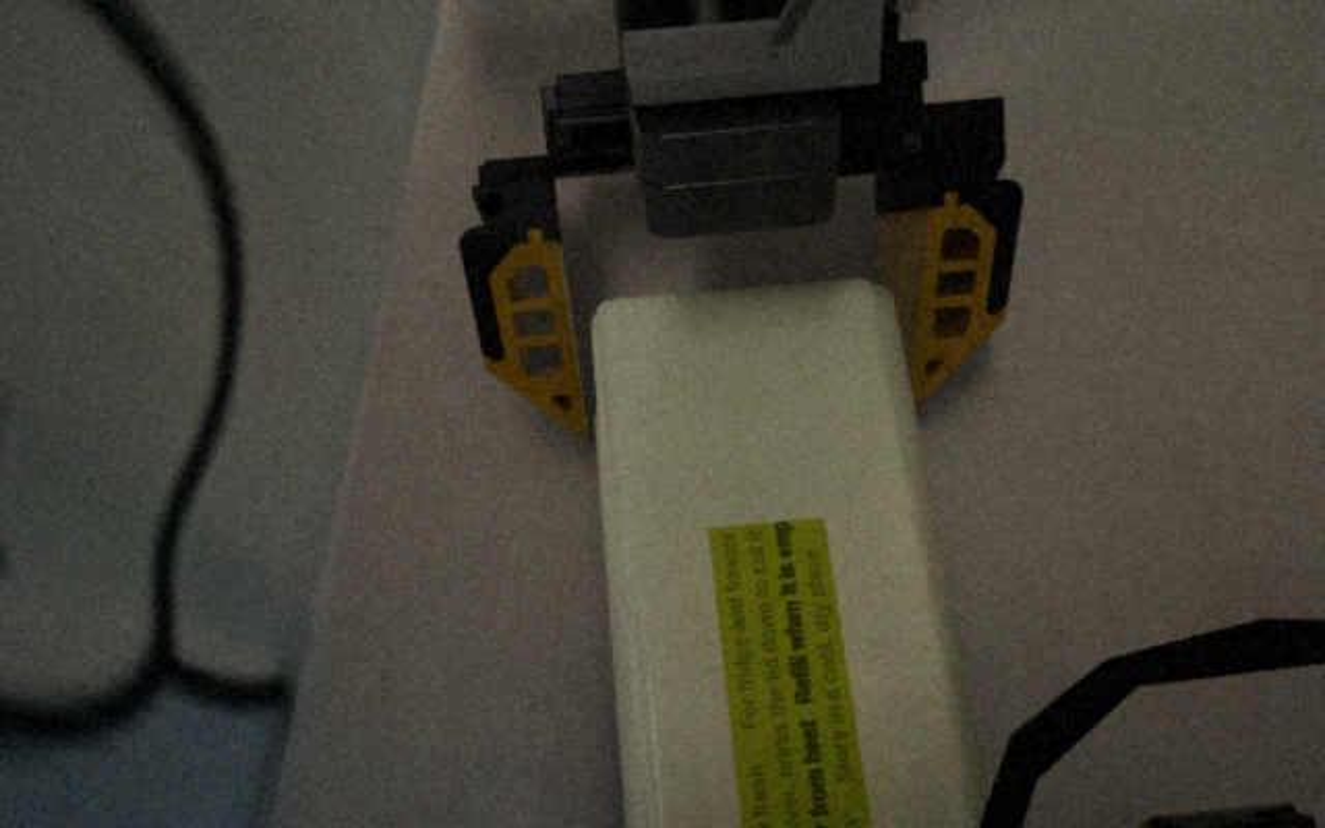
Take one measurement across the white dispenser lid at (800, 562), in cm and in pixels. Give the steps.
Actual size ≈ 8.1 cm
Opposite edges: (613, 588), (939, 543)
Apparent size = √((939 - 613)² + (588 - 543)²) = 329 px
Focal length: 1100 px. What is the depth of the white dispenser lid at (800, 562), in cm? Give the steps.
Depth = focal length × actual size / apparent size = 1100 × 8.1 / 329 = 27.1 cm
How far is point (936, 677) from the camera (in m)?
0.248
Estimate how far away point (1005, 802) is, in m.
0.110
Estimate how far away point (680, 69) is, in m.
0.228
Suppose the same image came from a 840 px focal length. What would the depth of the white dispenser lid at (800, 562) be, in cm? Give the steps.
Depth = focal length × actual size / apparent size = 840 × 8.1 / 329 = 20.7 cm
